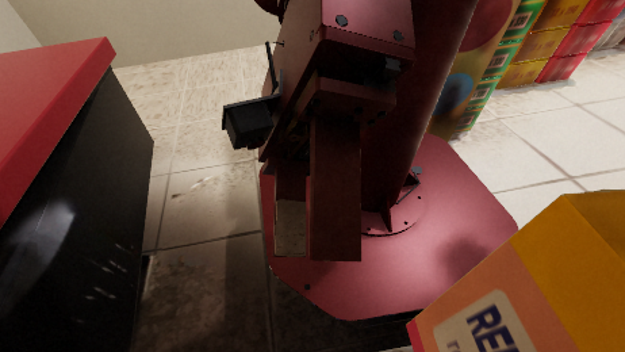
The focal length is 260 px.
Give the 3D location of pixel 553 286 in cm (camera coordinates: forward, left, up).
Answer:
(6.0, -4.9, -2.4)

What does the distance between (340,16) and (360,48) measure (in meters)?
0.015

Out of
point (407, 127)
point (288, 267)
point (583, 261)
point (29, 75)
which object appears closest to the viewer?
point (583, 261)

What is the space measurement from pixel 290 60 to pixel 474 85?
1025mm

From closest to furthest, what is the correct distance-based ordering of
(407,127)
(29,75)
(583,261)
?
(583,261), (407,127), (29,75)

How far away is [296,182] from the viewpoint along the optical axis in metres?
0.194

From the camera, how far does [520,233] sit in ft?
0.221

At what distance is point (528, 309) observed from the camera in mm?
66

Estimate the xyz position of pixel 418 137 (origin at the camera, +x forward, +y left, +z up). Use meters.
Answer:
(0.485, -0.177, 0.064)

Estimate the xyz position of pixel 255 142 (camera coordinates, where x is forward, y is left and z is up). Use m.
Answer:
(0.147, 0.036, 0.019)

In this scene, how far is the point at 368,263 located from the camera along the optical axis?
1.812ft

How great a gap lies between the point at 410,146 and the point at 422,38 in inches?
7.37

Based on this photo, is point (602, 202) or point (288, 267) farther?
point (288, 267)

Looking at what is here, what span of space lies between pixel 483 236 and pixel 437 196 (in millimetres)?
125

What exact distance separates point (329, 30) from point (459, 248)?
603 mm

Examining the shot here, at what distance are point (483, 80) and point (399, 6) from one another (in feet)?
3.652

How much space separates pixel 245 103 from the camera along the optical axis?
143mm

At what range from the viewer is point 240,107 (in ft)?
0.467

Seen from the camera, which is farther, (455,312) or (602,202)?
(455,312)

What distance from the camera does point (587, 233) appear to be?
53 millimetres

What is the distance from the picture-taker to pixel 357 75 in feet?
0.394

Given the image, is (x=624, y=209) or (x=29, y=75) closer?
(x=624, y=209)

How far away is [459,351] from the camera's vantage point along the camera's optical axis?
0.306 ft
